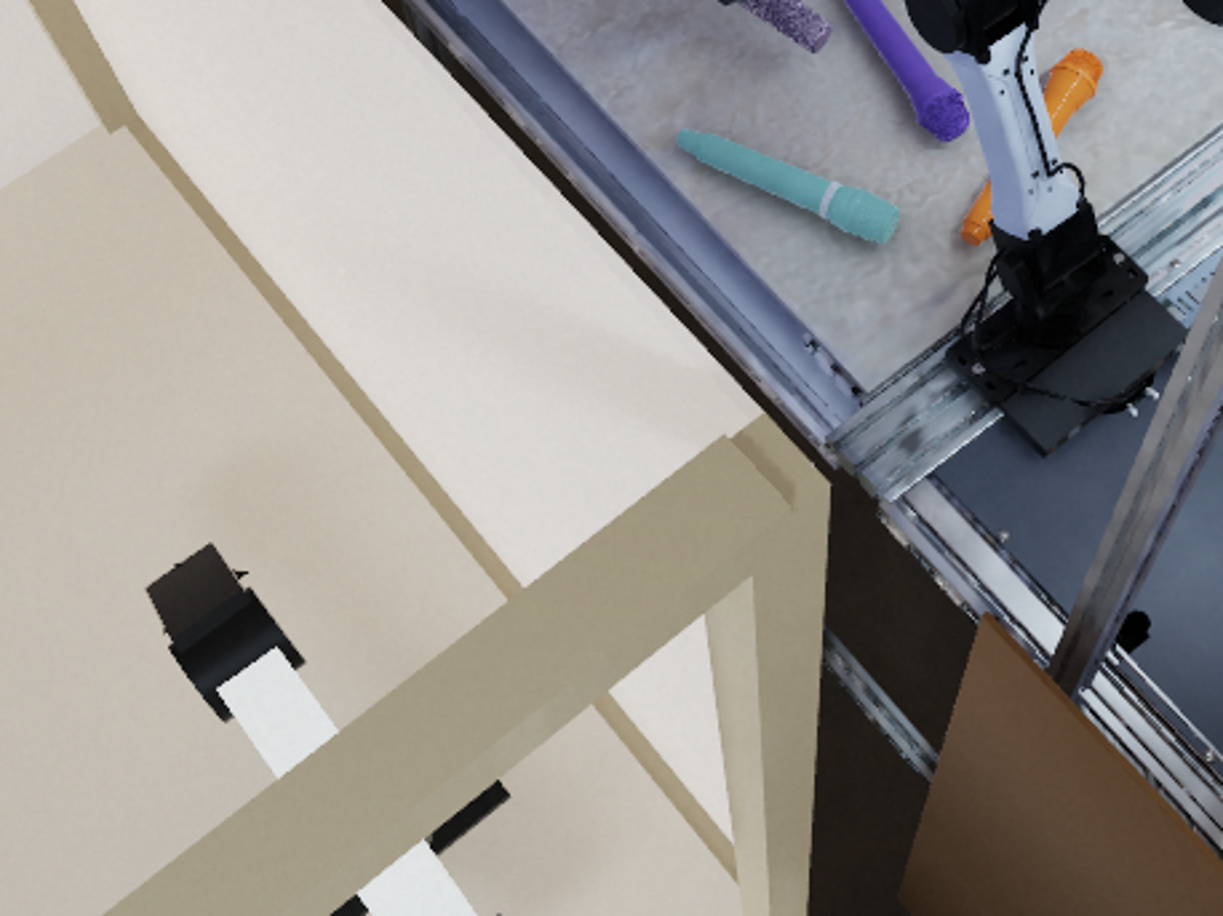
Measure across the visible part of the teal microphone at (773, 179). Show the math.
Actual size ≈ 23.8 cm
Edge pixels: (676, 143), (896, 226)
Apparent size = √((896 - 676)² + (226 - 143)²) = 235 px
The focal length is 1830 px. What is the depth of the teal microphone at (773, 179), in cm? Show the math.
Distance from the camera = focal length · actual size / apparent size = 1830 · 23.8 / 235 = 185.3 cm
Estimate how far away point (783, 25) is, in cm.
179.5
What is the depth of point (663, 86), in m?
1.855
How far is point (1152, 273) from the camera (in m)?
1.725
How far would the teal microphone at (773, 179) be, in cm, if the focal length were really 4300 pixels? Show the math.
Distance from the camera = focal length · actual size / apparent size = 4300 · 23.8 / 235 = 435.5 cm
